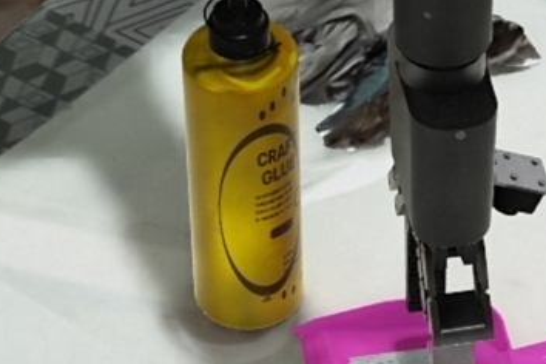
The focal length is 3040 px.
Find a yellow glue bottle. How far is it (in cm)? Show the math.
Pixel: (242, 124)
Edges: (188, 176), (300, 174)
Size in pixels = sqrt((300 - 188)^2 + (176 - 174)^2) = 112 px
Physical size: about 6.0 cm
Distance = focal length * physical size / size in pixels = 3040 * 6.0 / 112 = 162.9 cm
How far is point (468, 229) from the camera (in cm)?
150.0
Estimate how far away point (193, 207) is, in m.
1.640
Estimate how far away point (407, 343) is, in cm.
167.9
